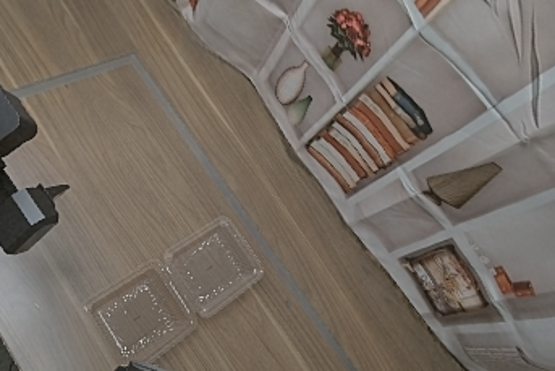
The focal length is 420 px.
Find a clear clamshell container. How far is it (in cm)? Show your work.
Location: (125, 336)
Endpoints: (99, 342), (250, 249)
Size in the image = √((250 - 99)² + (342 - 249)²) = 177 px
True size ≈ 31.0 cm
Depth = focal length × true size / size in the image = 420 × 31.0 / 177 = 73.6 cm
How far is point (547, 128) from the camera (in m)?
0.574
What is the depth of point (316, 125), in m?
0.866
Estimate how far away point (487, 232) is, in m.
0.731
